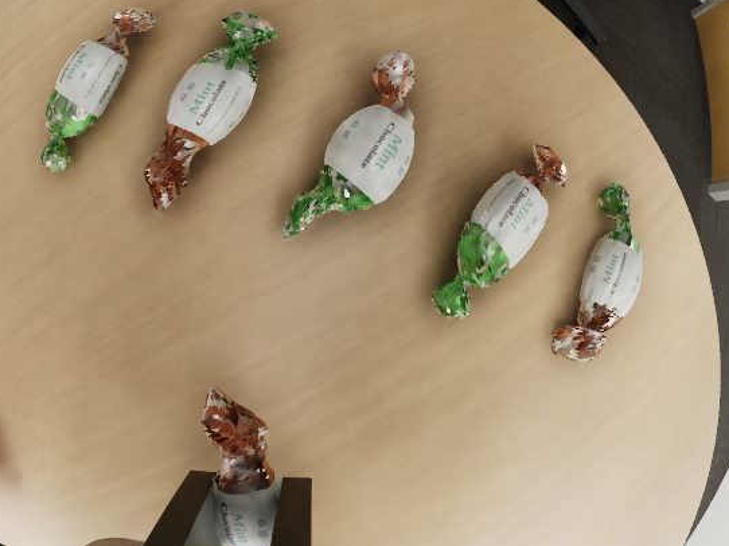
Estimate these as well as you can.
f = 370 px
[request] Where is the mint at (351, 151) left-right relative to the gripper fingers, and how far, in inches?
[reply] Right 0.9 inches.
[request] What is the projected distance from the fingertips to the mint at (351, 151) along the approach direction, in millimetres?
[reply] 13 millimetres.
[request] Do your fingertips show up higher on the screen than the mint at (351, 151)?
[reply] No.
